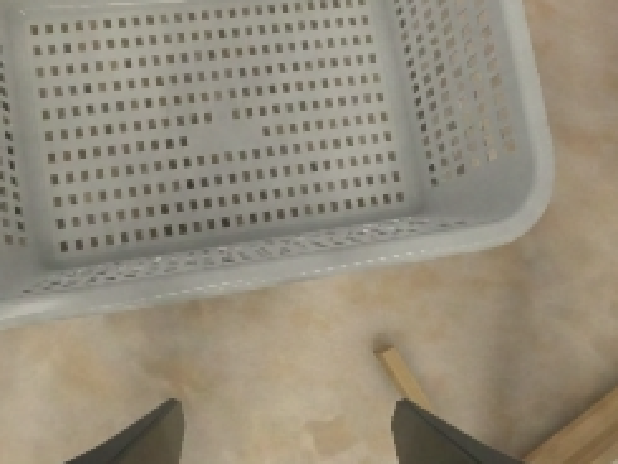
> Could you estimate how far the spot at pixel column 165, row 18 is from the camera, in centimetres?
37.3
> I'm wondering how far the spot at pixel column 377, row 220 is from the spot at pixel column 23, row 412. Give it in centimetres.
28.2
> Distance from camera to the spot at pixel column 314, row 34 minus distance to the spot at pixel column 107, row 427: what is it, in centimetres?
7.5
> From the camera, how far is the spot at pixel column 23, row 412, in centimetres?
30.7
> Is the spot at pixel column 79, row 344 less than 20cm out from the lens?
no
> Estimate depth: the spot at pixel column 422, row 306. Give it in centimetres.
37.2
